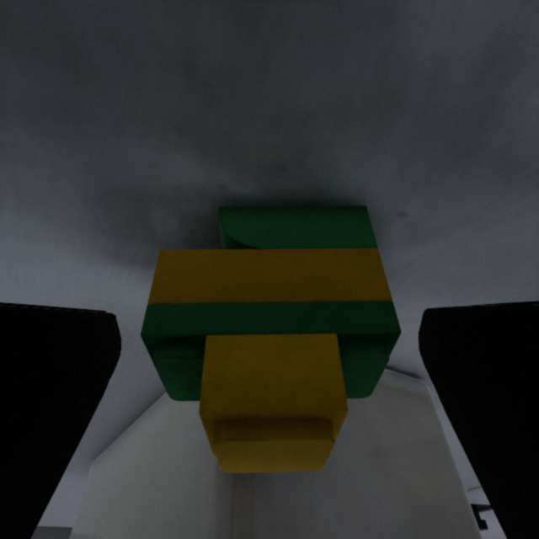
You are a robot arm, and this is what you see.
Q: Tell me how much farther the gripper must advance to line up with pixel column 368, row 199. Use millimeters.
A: 40 millimeters more.
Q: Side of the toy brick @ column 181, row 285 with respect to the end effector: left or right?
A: The toy brick @ column 181, row 285? left.
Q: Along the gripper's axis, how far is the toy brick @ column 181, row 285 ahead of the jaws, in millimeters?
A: About 7 millimeters, forward only.
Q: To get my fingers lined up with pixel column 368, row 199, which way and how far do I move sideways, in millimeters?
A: My estimate is 32 millimeters to the right.
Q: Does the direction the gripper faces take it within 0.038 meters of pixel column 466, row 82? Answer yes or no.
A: no
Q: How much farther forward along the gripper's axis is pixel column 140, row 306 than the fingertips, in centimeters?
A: Around 5.2 centimeters to go.
